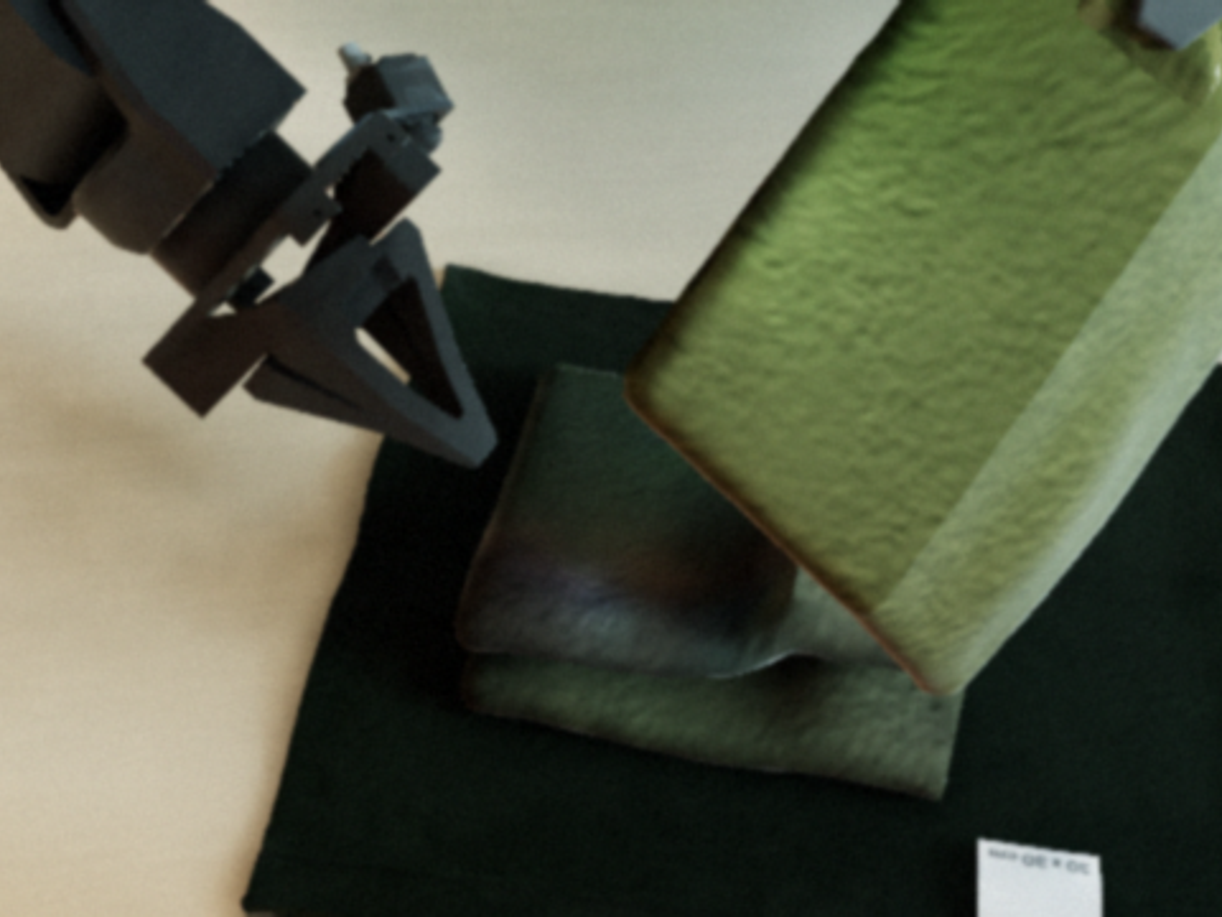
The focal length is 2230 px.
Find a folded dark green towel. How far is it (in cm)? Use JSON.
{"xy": [815, 711], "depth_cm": 68.1}
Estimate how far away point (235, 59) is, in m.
0.691
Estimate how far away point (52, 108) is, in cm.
68.2
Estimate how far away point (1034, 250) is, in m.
0.539
